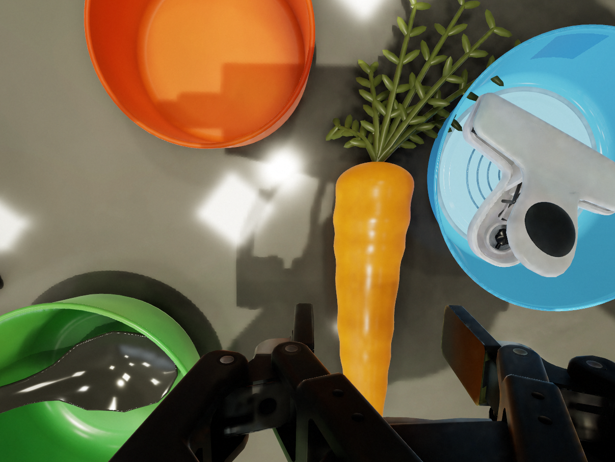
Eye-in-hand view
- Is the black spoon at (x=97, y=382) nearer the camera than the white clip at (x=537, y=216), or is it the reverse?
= white clip
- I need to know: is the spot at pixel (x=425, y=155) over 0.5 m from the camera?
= no
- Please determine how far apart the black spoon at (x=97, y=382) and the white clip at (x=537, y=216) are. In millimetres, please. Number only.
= 228
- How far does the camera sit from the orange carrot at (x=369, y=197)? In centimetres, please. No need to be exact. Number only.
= 17
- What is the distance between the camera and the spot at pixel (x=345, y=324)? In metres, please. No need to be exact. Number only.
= 0.18
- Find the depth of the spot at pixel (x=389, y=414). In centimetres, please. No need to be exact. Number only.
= 24
